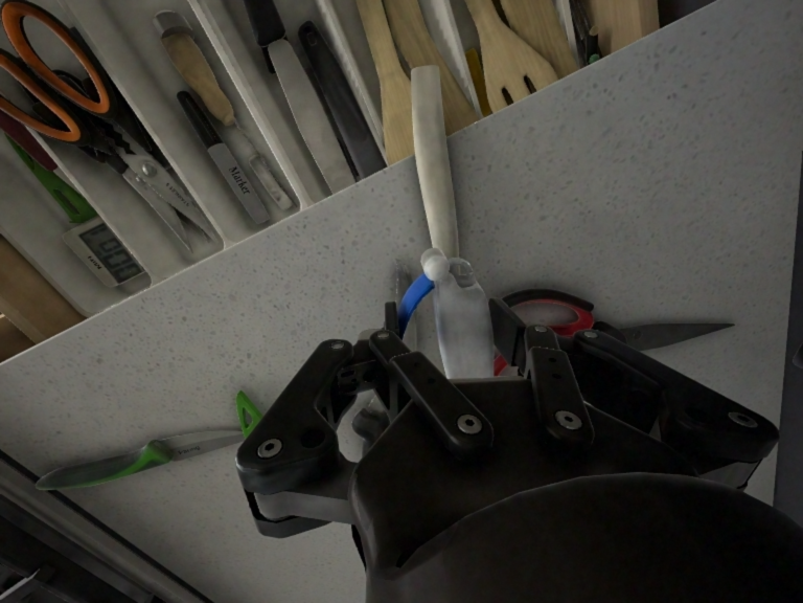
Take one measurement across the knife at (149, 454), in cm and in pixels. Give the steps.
Actual size ≈ 17.6 cm
Endpoints: (36, 488), (233, 430)
Size in the image = √((233 - 36)² + (488 - 430)²) = 205 px
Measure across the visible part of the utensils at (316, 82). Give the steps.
Actual size ≈ 6.0 cm
Endpoints: (286, 98), (342, 69)
Size in the image = √((342 - 286)² + (98 - 69)²) = 63 px
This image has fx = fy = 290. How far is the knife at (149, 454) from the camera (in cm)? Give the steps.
Distance from the camera = focal length × actual size / size in the image = 290 × 17.6 / 205 = 24.9 cm
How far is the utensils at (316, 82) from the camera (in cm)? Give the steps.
Distance from the camera = focal length × actual size / size in the image = 290 × 6.0 / 63 = 27.6 cm
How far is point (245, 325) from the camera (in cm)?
22.0
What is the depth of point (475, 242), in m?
0.208
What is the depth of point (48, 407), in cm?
23.5
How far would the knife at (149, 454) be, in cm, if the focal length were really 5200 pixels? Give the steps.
Distance from the camera = focal length × actual size / size in the image = 5200 × 17.6 / 205 = 446.4 cm
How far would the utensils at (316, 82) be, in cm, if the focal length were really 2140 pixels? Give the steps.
Distance from the camera = focal length × actual size / size in the image = 2140 × 6.0 / 63 = 203.8 cm
